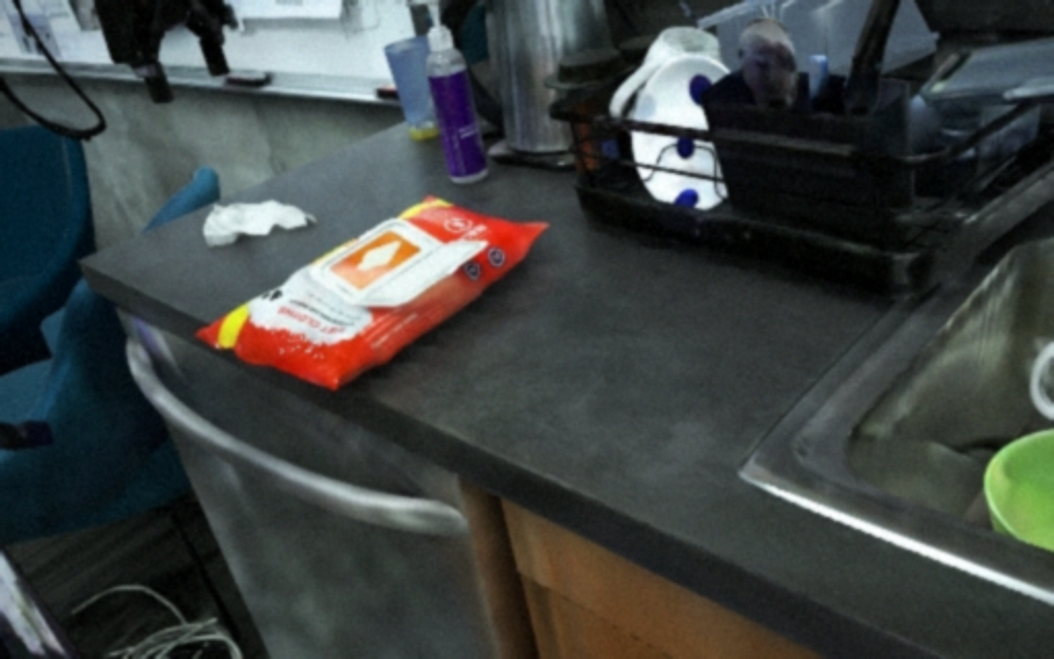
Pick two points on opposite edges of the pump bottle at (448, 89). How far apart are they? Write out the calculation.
Physical span ≈ 4.7 cm
Edge pixels: (431, 94), (471, 84)
Apparent span = √((471 - 431)² + (94 - 84)²) = 41 px
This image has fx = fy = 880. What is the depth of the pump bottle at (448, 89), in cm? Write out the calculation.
Depth = focal length × physical span / apparent span = 880 × 4.7 / 41 = 100.9 cm
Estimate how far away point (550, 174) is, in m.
1.05
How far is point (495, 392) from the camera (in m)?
0.65
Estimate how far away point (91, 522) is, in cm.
151.2
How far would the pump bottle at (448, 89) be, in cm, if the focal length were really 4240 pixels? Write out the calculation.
Depth = focal length × physical span / apparent span = 4240 × 4.7 / 41 = 486.0 cm
